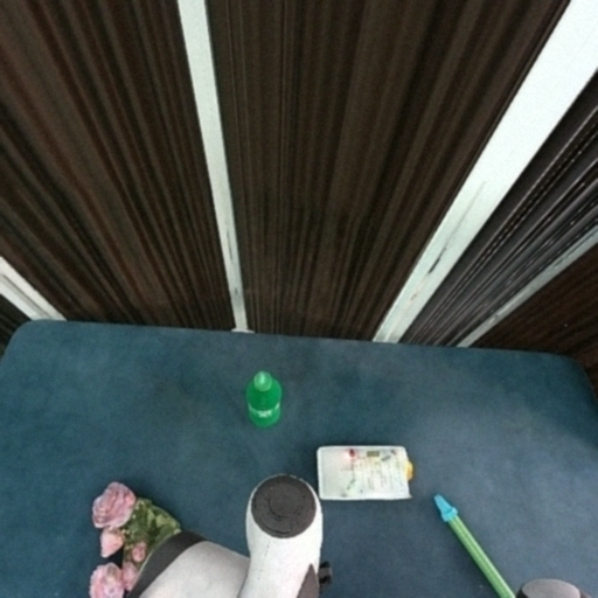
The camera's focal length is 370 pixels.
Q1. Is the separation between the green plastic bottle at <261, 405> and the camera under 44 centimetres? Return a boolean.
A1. false

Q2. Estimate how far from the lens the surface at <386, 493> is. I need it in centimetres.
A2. The range from the camera to the surface at <386, 493> is 70.4 centimetres.

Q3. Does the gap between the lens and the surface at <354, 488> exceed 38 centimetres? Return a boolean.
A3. true

